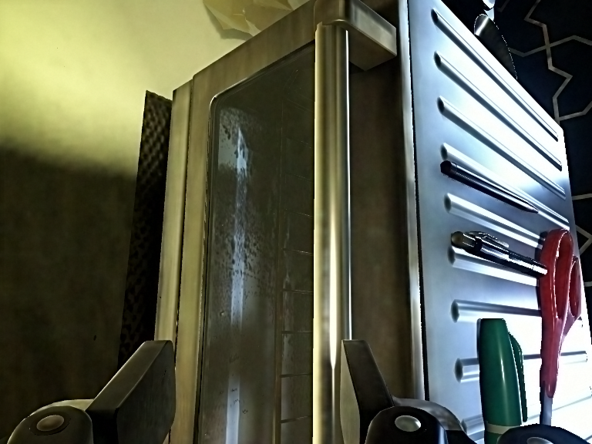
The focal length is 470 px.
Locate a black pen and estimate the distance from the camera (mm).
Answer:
(523, 265), 297 mm

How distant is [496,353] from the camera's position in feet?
0.780

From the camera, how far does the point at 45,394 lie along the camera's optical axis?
32.4 centimetres

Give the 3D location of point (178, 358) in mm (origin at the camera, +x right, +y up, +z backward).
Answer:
(-83, -97, -332)

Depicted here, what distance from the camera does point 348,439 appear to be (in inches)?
4.01

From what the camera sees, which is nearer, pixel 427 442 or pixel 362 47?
pixel 427 442

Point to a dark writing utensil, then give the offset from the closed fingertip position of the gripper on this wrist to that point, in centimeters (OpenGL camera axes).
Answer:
[522,205], offset (16.6, 5.1, -20.0)

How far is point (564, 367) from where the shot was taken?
1.155 ft

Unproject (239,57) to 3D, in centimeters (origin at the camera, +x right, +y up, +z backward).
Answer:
(-4.1, 11.9, -33.9)

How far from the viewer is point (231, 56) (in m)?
0.347

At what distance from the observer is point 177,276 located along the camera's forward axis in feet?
1.159

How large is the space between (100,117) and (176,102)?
6.3cm

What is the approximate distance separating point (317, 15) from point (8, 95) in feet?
0.808

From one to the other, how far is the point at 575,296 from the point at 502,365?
153 mm

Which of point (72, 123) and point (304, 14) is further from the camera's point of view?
point (72, 123)

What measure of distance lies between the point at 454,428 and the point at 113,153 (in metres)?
0.366

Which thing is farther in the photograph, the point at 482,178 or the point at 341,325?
the point at 482,178

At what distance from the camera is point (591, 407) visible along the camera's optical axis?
15.29 inches

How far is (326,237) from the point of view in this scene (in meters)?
0.192
